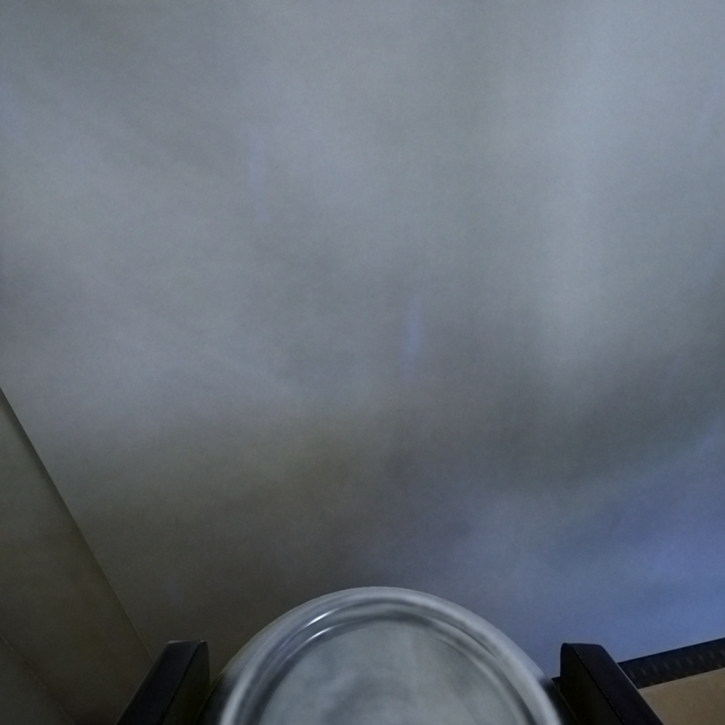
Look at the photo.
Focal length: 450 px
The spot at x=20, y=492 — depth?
55.8 centimeters from the camera.
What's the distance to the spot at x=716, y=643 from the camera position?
Somewhere near 93.1 centimeters.
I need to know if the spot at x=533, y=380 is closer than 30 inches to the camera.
Yes.
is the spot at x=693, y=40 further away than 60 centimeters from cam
No.
